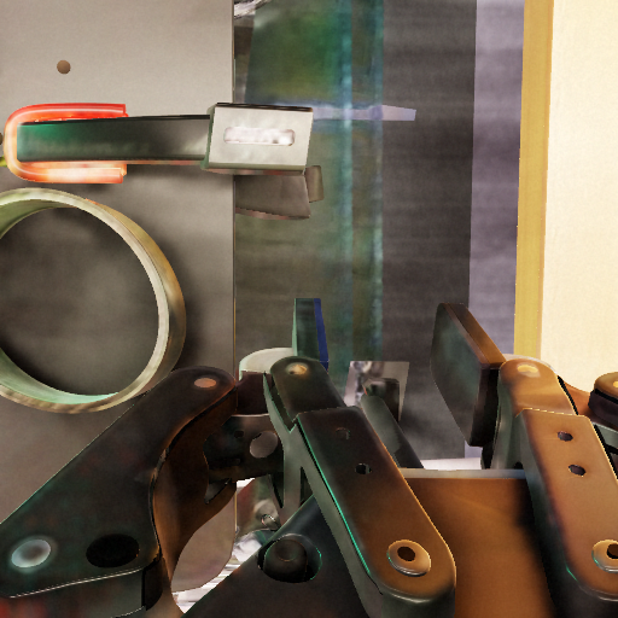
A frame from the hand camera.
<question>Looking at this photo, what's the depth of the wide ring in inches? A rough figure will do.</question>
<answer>9</answer>
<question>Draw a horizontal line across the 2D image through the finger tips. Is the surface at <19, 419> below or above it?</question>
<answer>below</answer>
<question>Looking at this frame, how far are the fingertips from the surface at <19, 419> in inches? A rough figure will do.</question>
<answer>6</answer>
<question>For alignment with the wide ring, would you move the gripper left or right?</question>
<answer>left</answer>
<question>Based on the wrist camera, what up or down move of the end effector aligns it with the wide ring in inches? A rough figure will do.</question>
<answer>down by 1</answer>
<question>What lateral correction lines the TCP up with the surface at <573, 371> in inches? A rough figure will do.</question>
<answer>right by 3</answer>
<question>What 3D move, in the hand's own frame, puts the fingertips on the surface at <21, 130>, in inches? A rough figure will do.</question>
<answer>left by 4, up by 2, forward by 3</answer>
